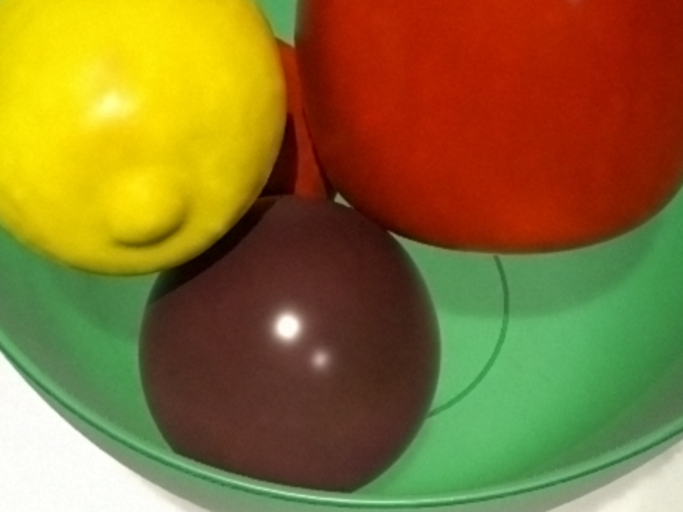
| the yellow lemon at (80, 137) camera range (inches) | 8.9 |
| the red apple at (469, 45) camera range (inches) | 9.4 |
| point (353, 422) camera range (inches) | 10.0 |
